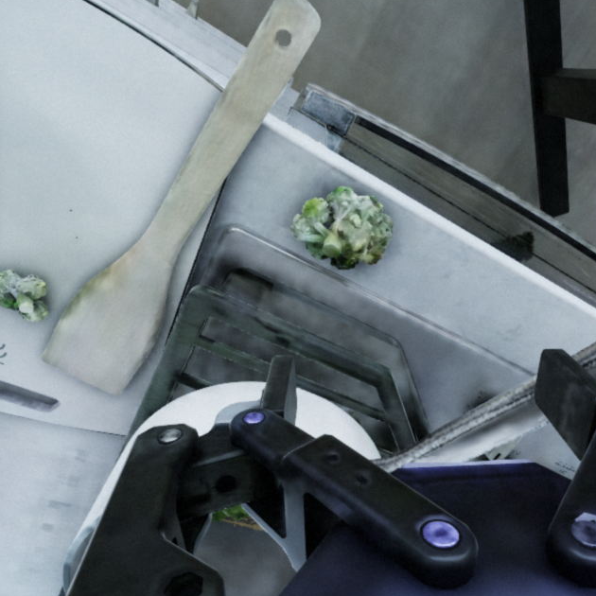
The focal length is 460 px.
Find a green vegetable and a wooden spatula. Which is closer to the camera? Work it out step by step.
Green vegetable: at (352, 245), depth ≈ 29.9 cm
Wooden spatula: at (133, 317), depth ≈ 33.3 cm
Compare the depths: 29.9 < 33.3
Closer: green vegetable
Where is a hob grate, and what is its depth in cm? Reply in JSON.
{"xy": [232, 300], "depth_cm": 30.6}
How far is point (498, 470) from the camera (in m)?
0.101
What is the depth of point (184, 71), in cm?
26.2
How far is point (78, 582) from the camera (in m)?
0.072
